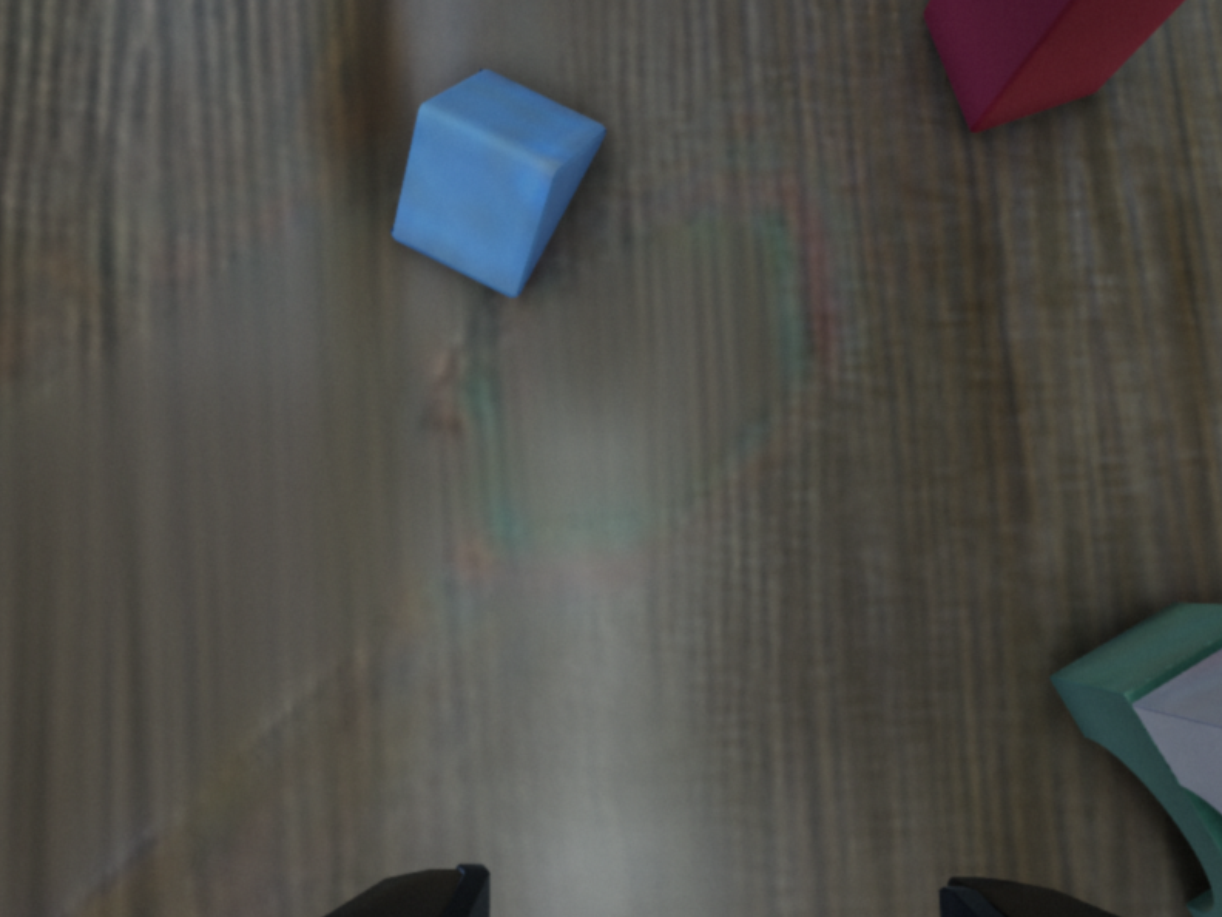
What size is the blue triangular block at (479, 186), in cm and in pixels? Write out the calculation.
True size ≈ 4.1 cm
Edge pixels: (441, 263), (529, 88)
Size in pixels = sqrt((529 - 441)^2 + (263 - 88)^2) = 196 px
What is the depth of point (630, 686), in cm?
19.5
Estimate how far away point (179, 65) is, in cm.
20.9
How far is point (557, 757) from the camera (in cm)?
19.3
